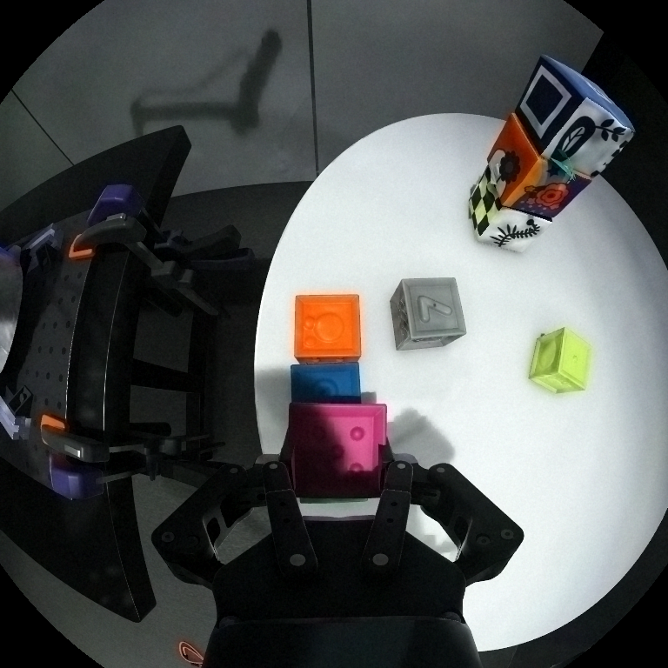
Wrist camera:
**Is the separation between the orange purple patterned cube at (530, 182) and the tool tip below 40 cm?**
yes

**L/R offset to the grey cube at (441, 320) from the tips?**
9.3 cm to the right

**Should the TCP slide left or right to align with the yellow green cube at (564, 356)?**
right

